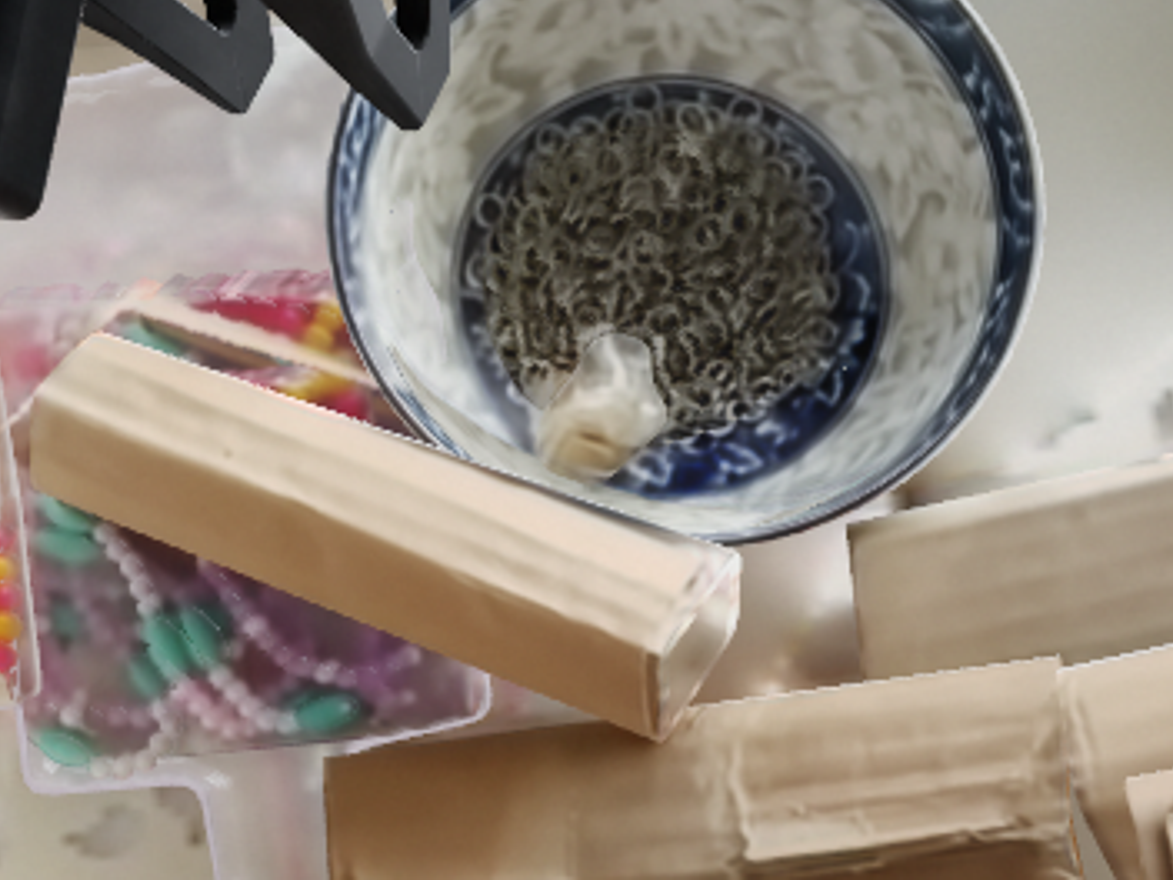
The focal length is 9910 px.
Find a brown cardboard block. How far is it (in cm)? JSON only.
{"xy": [611, 578], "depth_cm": 160.2}
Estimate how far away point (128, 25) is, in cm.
161.8
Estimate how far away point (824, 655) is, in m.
1.676
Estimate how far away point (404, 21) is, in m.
1.629
